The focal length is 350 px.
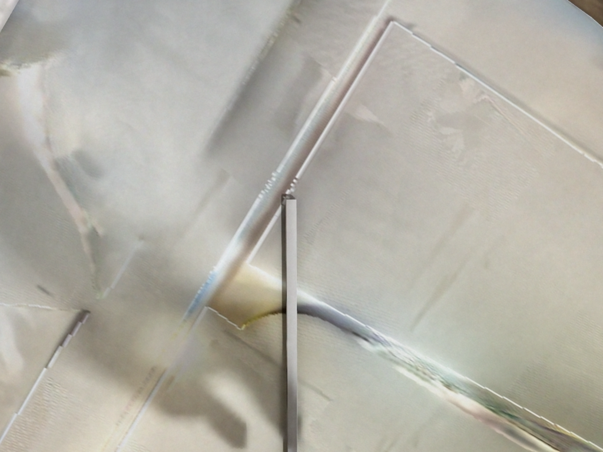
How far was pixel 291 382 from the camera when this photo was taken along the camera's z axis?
0.592ft

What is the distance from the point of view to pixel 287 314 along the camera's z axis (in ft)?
0.581

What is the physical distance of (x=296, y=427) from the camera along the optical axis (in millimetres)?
183

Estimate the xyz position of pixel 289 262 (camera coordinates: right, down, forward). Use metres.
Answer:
(-0.006, 0.019, 0.174)

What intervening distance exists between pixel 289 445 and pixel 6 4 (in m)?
0.254

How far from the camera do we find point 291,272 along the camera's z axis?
0.573ft

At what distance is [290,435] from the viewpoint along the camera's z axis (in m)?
0.183

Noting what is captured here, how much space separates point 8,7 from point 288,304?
191 mm

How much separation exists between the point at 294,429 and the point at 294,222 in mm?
110

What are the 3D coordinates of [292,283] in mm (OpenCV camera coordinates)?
(-5, 29, 175)

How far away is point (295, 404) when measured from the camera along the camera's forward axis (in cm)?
18.2

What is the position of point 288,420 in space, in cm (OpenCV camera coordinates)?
(-0.7, 10.2, 18.2)

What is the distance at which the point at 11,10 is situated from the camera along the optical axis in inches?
6.34

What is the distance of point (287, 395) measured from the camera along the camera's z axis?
0.595 ft

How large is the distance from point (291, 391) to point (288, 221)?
8.9cm

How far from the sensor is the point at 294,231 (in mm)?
173

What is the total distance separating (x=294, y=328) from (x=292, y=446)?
0.065m
